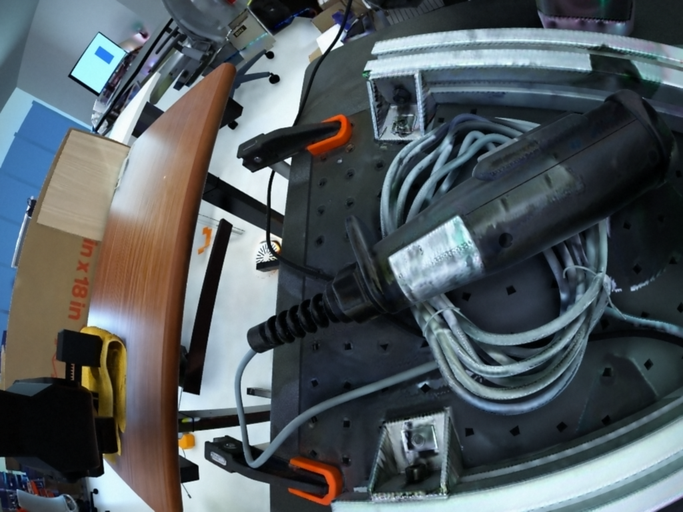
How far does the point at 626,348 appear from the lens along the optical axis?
0.108m

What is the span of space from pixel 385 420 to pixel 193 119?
41.8 centimetres

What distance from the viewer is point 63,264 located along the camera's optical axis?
42.9cm

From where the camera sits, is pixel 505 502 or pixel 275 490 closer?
pixel 505 502

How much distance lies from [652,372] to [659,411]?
0.024 metres

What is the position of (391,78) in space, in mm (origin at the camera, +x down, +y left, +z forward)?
(-121, -34, 190)

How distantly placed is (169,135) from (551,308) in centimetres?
50.8

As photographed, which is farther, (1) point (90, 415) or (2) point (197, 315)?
(2) point (197, 315)

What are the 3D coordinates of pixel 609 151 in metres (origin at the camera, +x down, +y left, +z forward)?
(-0.044, -0.114, 0.094)

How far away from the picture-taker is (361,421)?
0.174 meters

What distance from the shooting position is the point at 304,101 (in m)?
0.297

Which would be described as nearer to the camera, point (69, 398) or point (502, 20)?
point (69, 398)

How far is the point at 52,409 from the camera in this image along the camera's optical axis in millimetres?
125

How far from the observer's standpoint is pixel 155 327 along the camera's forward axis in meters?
0.277

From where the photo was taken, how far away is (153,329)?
0.914 ft

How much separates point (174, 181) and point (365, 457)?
351 millimetres

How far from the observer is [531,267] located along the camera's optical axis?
14.8cm
